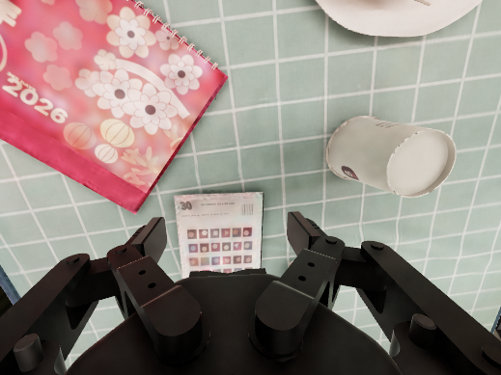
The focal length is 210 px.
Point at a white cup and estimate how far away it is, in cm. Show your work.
Position in the image: (392, 168)
Opposite edges: (383, 189), (397, 122)
Size in the image = sqrt((397 - 383)**2 + (189 - 122)**2) = 68 px
Physical size ~ 5.8 cm
Distance from the camera = focal length * physical size / size in the image = 210 * 5.8 / 68 = 17.9 cm
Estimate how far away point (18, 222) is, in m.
0.24
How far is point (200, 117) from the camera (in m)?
0.20
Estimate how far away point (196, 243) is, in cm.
24.3
